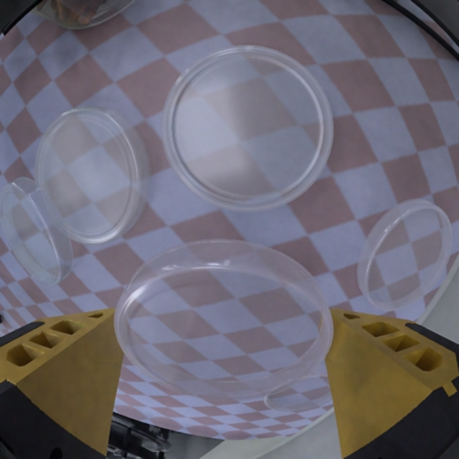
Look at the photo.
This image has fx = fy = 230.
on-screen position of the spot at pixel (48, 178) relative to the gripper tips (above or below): above
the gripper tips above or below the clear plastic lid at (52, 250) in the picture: below
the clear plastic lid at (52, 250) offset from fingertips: left: 109 millimetres / up: 13 millimetres / forward: 36 millimetres
